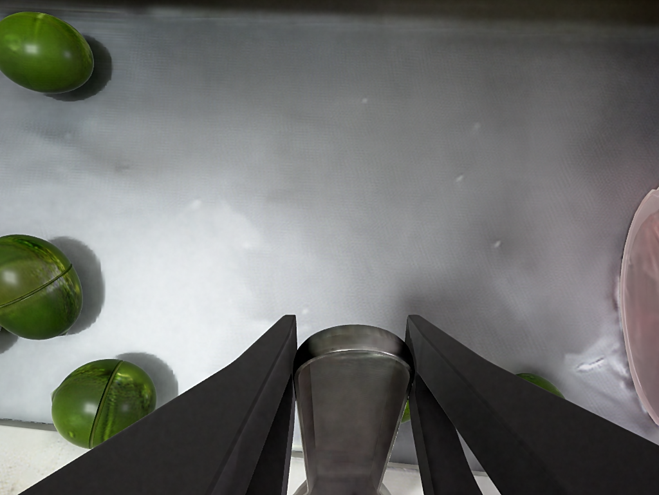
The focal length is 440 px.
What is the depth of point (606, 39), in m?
0.31
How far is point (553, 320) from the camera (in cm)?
28.8
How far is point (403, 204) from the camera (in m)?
0.29
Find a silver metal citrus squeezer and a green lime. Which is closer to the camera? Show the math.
Silver metal citrus squeezer: at (332, 381), depth ≈ 10.9 cm
Green lime: at (40, 55), depth ≈ 26.3 cm
Comparison: 10.9 < 26.3
Answer: silver metal citrus squeezer
